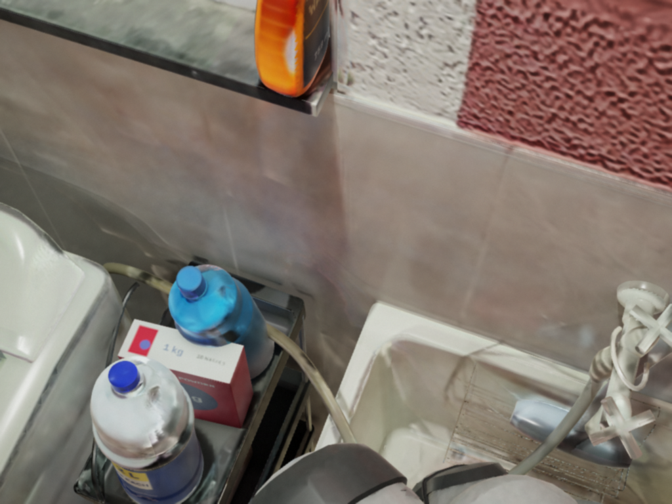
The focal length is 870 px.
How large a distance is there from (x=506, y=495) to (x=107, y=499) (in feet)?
2.362

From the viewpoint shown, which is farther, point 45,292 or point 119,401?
point 45,292

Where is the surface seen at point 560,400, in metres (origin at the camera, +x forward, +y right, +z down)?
(1.091, 0.281, 0.186)

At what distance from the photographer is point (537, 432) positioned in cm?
108.5

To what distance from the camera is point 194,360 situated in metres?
1.001

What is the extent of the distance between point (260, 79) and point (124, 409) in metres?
0.356

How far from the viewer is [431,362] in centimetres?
114.1

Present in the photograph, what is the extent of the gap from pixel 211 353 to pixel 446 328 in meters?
0.304

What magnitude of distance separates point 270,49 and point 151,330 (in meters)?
0.426

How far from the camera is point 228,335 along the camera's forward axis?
100.4cm

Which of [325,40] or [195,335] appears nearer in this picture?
[325,40]

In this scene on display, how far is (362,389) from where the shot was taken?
1084mm

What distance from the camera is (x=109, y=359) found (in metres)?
1.121

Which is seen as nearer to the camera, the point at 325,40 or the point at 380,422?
the point at 325,40

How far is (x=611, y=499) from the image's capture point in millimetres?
1267

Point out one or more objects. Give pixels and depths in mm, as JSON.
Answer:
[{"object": "blue bottle", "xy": [222, 326], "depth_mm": 981}]

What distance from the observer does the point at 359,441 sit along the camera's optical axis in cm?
115.4

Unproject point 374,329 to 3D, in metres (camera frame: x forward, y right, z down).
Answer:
(1.114, 0.049, 0.099)
